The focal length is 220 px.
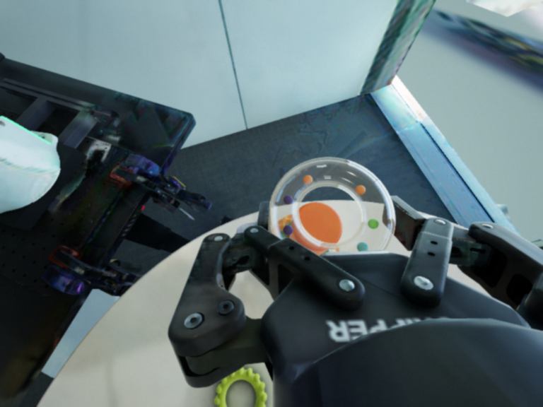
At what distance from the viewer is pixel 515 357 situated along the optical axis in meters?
0.033

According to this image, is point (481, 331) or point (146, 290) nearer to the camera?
point (481, 331)

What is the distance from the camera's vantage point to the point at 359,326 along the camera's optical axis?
67 millimetres

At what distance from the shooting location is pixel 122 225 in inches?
17.09

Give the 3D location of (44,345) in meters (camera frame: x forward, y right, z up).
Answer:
(0.362, -0.377, -0.235)

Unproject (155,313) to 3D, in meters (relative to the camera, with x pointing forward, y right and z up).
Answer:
(0.331, -0.175, -0.166)

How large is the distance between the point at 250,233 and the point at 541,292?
0.356 feet

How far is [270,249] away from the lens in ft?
0.319

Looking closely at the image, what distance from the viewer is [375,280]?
0.274ft

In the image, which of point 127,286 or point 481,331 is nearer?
point 481,331

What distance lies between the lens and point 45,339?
365 mm

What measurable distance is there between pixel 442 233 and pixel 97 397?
447 mm

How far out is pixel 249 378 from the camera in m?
0.289

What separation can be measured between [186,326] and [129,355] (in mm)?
352

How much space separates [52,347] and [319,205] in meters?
0.516

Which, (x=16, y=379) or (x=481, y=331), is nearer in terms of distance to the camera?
(x=481, y=331)

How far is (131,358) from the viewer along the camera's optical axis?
311mm

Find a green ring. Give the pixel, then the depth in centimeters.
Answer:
(255, 382), 28.8 centimeters
